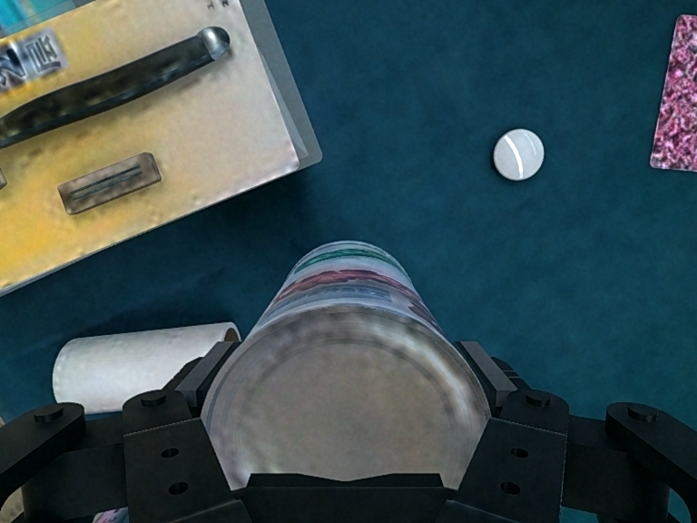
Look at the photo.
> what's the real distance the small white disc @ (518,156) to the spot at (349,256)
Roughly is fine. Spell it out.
fifteen centimetres
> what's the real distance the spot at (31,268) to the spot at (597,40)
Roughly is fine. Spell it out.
thirty-two centimetres
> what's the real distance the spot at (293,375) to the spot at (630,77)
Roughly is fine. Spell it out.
twenty-eight centimetres
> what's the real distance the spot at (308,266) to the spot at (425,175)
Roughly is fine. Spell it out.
thirteen centimetres
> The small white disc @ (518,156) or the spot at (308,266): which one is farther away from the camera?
the small white disc @ (518,156)
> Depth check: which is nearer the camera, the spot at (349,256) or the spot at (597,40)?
the spot at (349,256)
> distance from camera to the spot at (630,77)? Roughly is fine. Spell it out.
twenty-six centimetres
